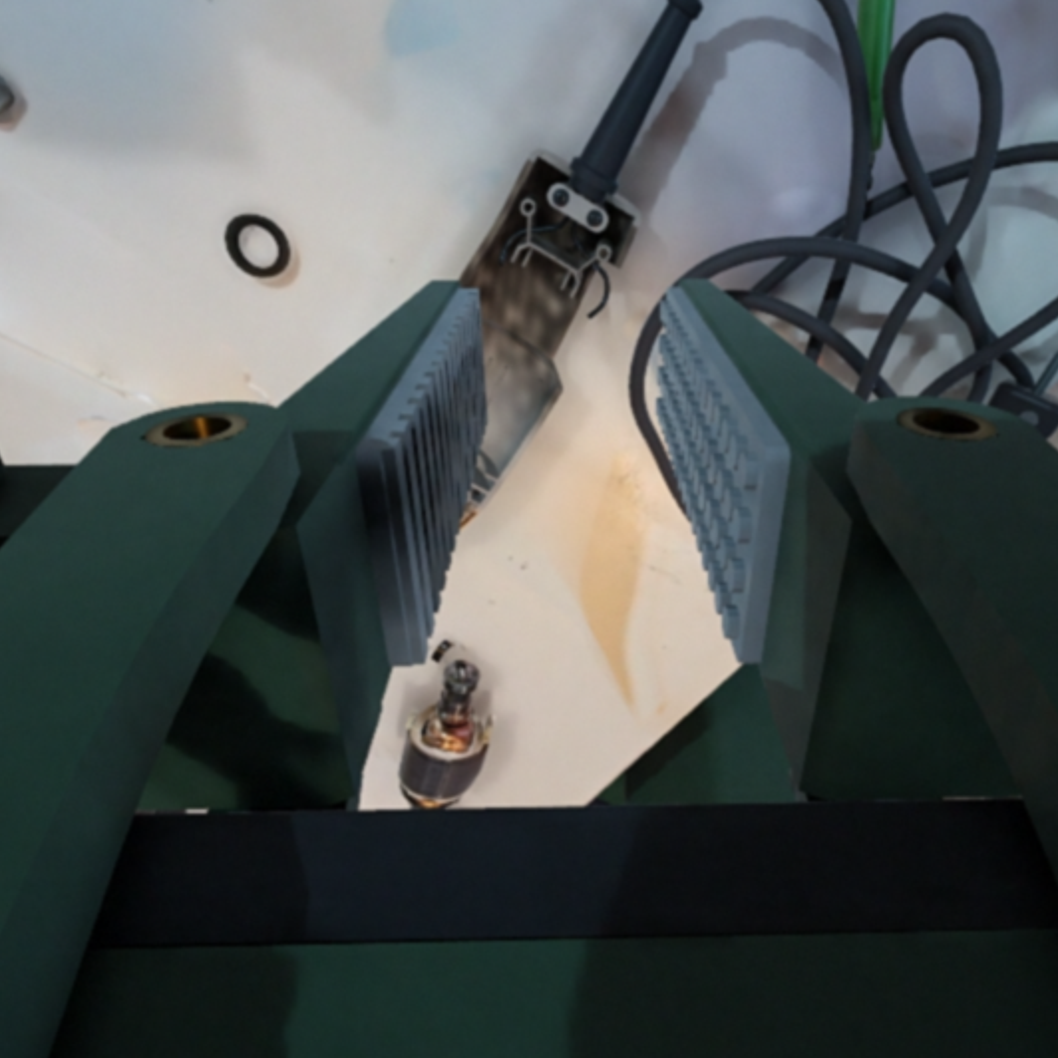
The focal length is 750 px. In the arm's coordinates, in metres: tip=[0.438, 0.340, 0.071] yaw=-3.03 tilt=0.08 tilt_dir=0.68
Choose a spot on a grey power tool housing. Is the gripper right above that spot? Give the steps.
Grey power tool housing: at (539, 257)
Spot straight below the gripper: (598, 218)
Offset right in the image ≈ -0.021 m
Offset up in the image ≈ -0.017 m
Image right, in the arm's axes = (cos(yaw), sin(yaw)) = (cos(-3.03), sin(-3.03)) = (-0.994, -0.111)
Image up, in the arm's axes = (-sin(yaw), cos(yaw)) = (0.111, -0.994)
Move = offset right * image right + offset up * image up = -0.021 * (-0.994, -0.111) + (-0.017) * (0.111, -0.994) = (0.019, 0.019) m
Target = tip + move = (0.438, 0.340) + (0.019, 0.019) = (0.457, 0.359) m
Distance to move = sqrt(0.019^2 + 0.019^2) = 0.027 m
Lined up (within 0.02 m)? 0.027 >= 0.02, so no
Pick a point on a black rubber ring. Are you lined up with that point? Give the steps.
Black rubber ring: at (277, 235)
Spot straight below the gripper: (598, 218)
Offset right in the image ≈ -0.117 m
Offset up in the image ≈ -0.011 m
Image right, in the arm's axes = (cos(yaw), sin(yaw)) = (cos(-3.03), sin(-3.03)) = (-0.994, -0.111)
Image up, in the arm's axes = (-sin(yaw), cos(yaw)) = (0.111, -0.994)
Move = offset right * image right + offset up * image up = -0.117 * (-0.994, -0.111) + (-0.011) * (0.111, -0.994) = (0.115, 0.024) m
Target = tip + move = (0.438, 0.340) + (0.115, 0.024) = (0.553, 0.364) m
Distance to move = sqrt(0.115^2 + 0.024^2) = 0.117 m
Lined up (within 0.02 m)? 0.117 >= 0.02, so no
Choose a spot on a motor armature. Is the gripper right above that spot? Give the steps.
Motor armature: at (428, 772)
Spot straight below the gripper: (598, 218)
Offset right in the image ≈ -0.081 m
Offset up in the image ≈ -0.252 m
Image right, in the arm's axes = (cos(yaw), sin(yaw)) = (cos(-3.03), sin(-3.03)) = (-0.994, -0.111)
Image up, in the arm's axes = (-sin(yaw), cos(yaw)) = (0.111, -0.994)
Move = offset right * image right + offset up * image up = -0.081 * (-0.994, -0.111) + (-0.252) * (0.111, -0.994) = (0.053, 0.259) m
Target = tip + move = (0.438, 0.340) + (0.053, 0.259) = (0.491, 0.599) m
Distance to move = sqrt(0.053^2 + 0.259^2) = 0.264 m
Lined up (within 0.02 m)? 0.264 >= 0.02, so no
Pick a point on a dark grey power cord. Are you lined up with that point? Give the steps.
Dark grey power cord: at (1015, 392)
Spot straight below the gripper: (598, 218)
Offset right in the image ≈ 0.152 m
Offset up in the image ≈ -0.059 m
Image right, in the arm's axes = (cos(yaw), sin(yaw)) = (cos(-3.03), sin(-3.03)) = (-0.994, -0.111)
Image up, in the arm's axes = (-sin(yaw), cos(yaw)) = (0.111, -0.994)
Move = offset right * image right + offset up * image up = 0.152 * (-0.994, -0.111) + (-0.059) * (0.111, -0.994) = (-0.158, 0.042) m
Target = tip + move = (0.438, 0.340) + (-0.158, 0.042) = (0.280, 0.382) m
Distance to move = sqrt((-0.158)^2 + 0.042^2) = 0.163 m
Lined up (within 0.02 m)? 0.163 >= 0.02, so no
